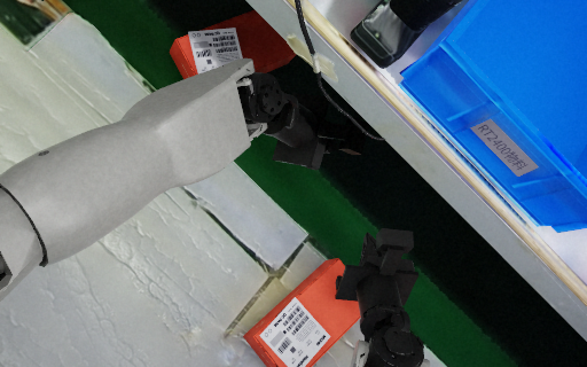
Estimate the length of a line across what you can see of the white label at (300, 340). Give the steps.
Real size ~ 8.1 cm
Edges: (276, 316), (315, 355)
Size in pixels = sqrt((315 - 276)**2 + (355 - 316)**2) = 55 px
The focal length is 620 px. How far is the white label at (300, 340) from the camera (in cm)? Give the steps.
Depth = focal length * real size / size in pixels = 620 * 8.1 / 55 = 91.3 cm
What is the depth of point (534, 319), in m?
1.13
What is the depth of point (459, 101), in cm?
57.5
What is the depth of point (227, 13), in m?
1.03
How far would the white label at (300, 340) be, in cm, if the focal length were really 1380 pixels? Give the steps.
Depth = focal length * real size / size in pixels = 1380 * 8.1 / 55 = 203.2 cm
